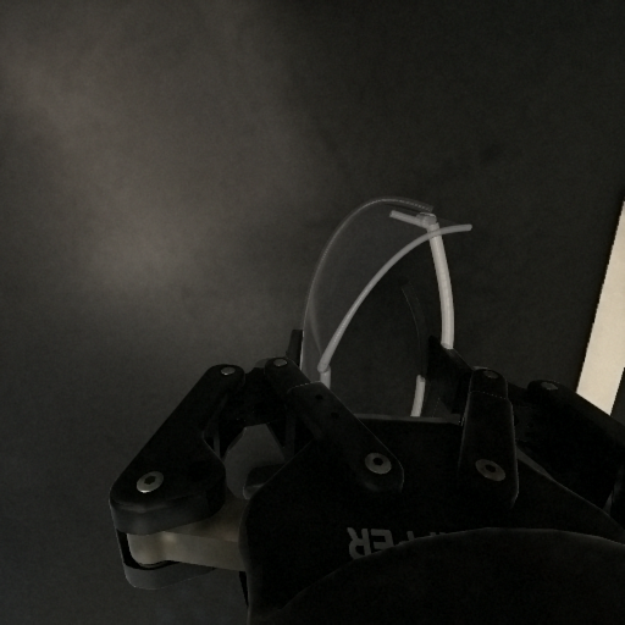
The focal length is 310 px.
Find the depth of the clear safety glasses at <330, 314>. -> In camera coordinates, the clear safety glasses at <330, 314> has a depth of 118 mm.
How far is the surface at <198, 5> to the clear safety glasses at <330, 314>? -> A string stretched from the surface at <198, 5> to the clear safety glasses at <330, 314> would measure 150 mm.
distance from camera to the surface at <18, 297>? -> Along the camera's viewing axis, the surface at <18, 297> is 186 mm out.
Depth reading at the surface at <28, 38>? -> From where the picture was taken, the surface at <28, 38> is about 144 mm away.
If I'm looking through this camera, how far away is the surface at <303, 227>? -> From where the picture was taken, the surface at <303, 227> is about 169 mm away.
